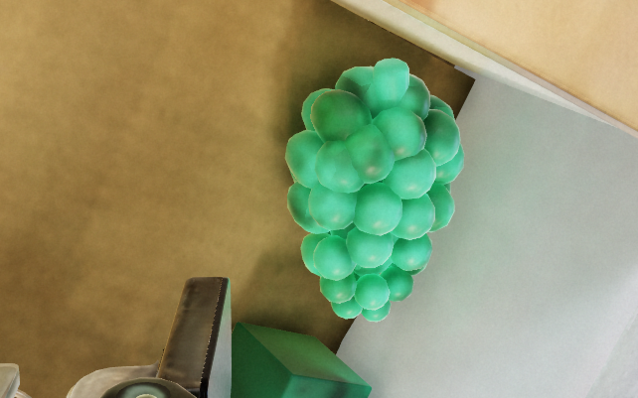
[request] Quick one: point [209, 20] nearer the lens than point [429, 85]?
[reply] yes
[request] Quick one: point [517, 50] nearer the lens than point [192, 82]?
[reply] yes
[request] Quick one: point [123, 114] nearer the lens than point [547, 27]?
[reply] no
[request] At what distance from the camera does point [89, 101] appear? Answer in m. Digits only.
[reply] 0.212
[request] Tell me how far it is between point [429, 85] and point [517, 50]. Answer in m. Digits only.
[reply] 0.115
